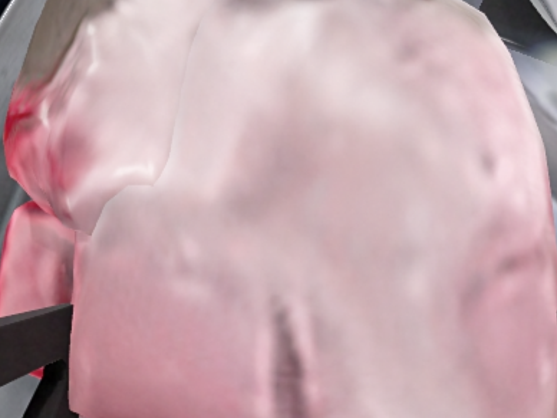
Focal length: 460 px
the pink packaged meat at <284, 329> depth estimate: 80mm
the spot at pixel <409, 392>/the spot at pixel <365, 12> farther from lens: the spot at pixel <365, 12>
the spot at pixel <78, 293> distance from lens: 90mm
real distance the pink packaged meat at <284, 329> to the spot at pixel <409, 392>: 24mm
